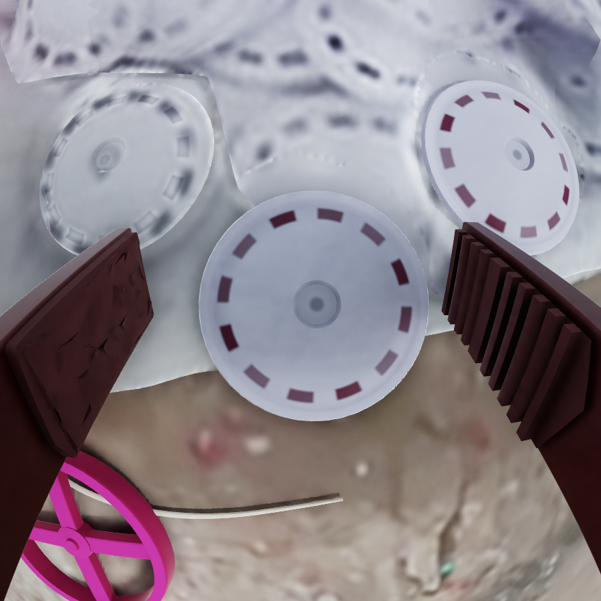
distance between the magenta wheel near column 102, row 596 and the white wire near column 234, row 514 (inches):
2.5
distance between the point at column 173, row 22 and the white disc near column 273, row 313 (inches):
3.2
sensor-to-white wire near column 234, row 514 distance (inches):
3.3
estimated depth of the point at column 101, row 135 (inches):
3.0
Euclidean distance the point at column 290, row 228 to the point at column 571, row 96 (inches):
4.1
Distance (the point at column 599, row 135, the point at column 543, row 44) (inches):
1.4
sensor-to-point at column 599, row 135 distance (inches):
3.1
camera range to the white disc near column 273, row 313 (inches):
3.0
